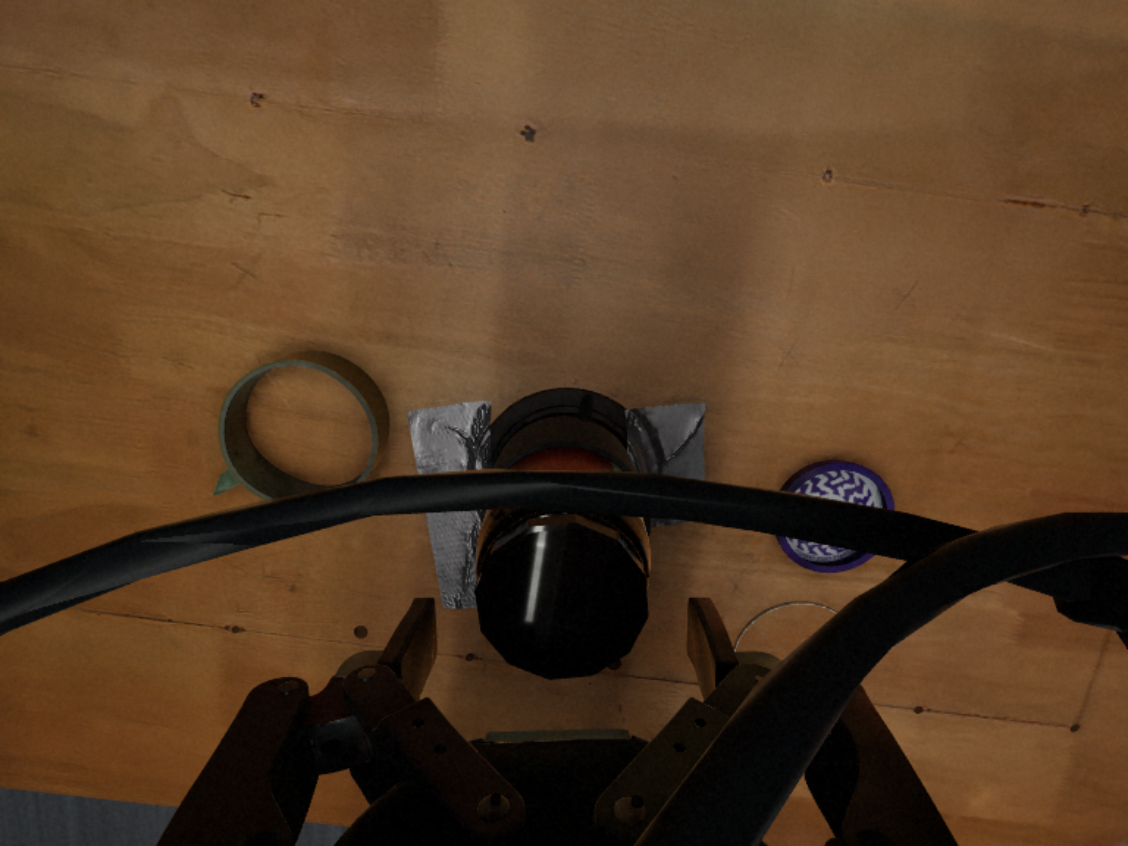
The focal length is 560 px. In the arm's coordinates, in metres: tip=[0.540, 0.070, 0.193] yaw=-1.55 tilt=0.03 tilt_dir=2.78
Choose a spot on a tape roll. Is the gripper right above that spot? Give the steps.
Tape roll: pixel (256, 467)
Going straight down, the gripper lands at: (566, 491)
Offset right in the image ≈ -0.172 m
Offset up in the image ≈ 0.016 m
Image right, in the arm's axes = (cos(yaw), sin(yaw)) = (cos(-1.55), sin(-1.55)) = (0.021, -1.000)
Image up, in the arm's axes = (-sin(yaw), cos(yaw)) = (1.000, 0.021)
Move = offset right * image right + offset up * image up = -0.172 * (0.021, -1.000) + 0.016 * (1.000, 0.021) = (0.012, 0.172) m
Goal = tip + move = (0.540, 0.070) + (0.012, 0.172) = (0.552, 0.242) m
Distance to move = sqrt(0.012^2 + 0.172^2) = 0.172 m
Lined up (within 0.02 m)? 0.172 >= 0.02, so no
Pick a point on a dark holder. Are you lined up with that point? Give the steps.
Dark holder: pixel (570, 429)
Going straight down, the gripper lands at: (566, 491)
Offset right in the image ≈ 0.002 m
Offset up in the image ≈ 0.045 m
Image right, in the arm's axes = (cos(yaw), sin(yaw)) = (cos(-1.55), sin(-1.55)) = (0.021, -1.000)
Image up, in the arm's axes = (-sin(yaw), cos(yaw)) = (1.000, 0.021)
Move = offset right * image right + offset up * image up = 0.002 * (0.021, -1.000) + 0.045 * (1.000, 0.021) = (0.045, -0.001) m
Goal = tip + move = (0.540, 0.070) + (0.045, -0.001) = (0.585, 0.069) m
Distance to move = sqrt(0.045^2 + (-0.001)^2) = 0.045 m
Lined up (within 0.02 m)? 0.045 >= 0.02, so no
